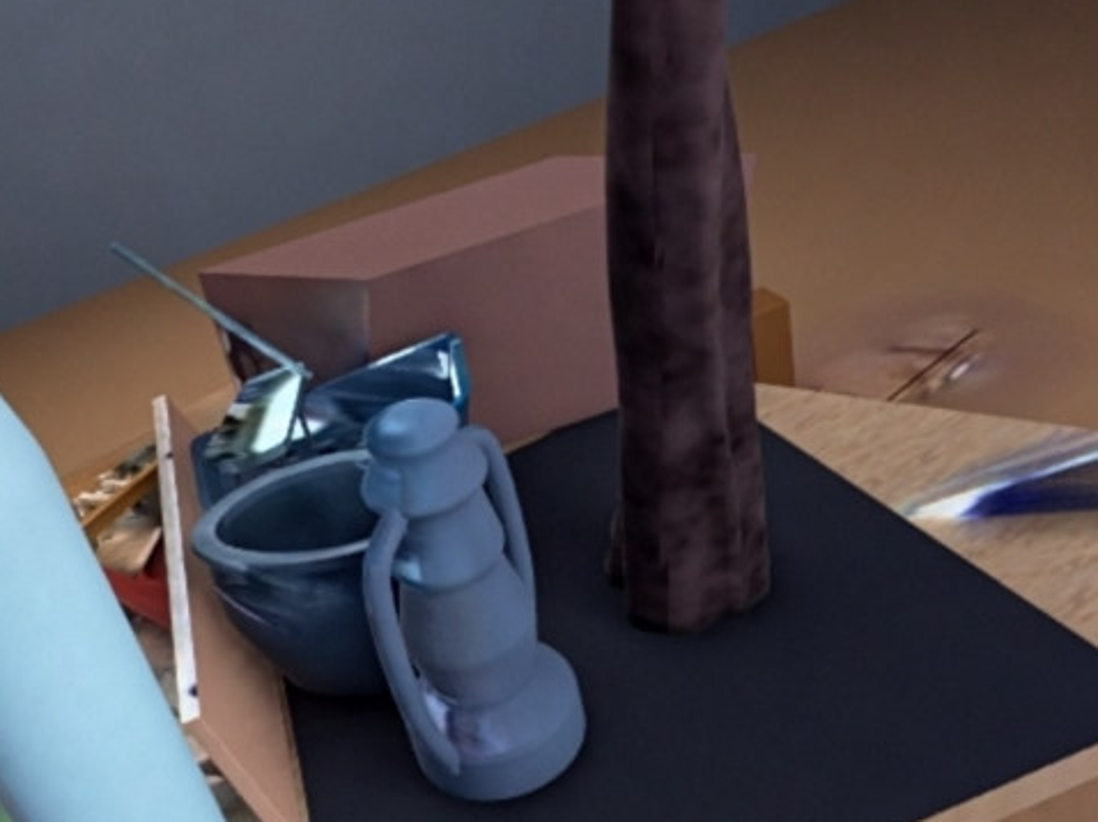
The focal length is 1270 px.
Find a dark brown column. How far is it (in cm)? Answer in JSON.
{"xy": [676, 538], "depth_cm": 87.0}
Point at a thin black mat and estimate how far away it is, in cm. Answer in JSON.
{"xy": [807, 687], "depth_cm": 86.2}
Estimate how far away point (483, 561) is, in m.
0.761
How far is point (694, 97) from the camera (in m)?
0.655
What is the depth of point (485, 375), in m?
1.139
